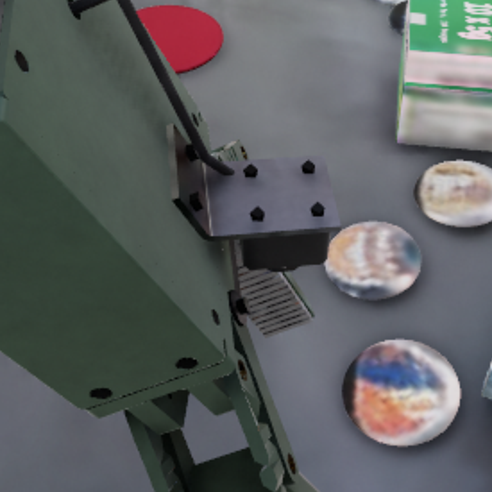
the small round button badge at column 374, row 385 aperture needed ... 0.060 metres
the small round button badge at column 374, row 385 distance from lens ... 0.433 metres
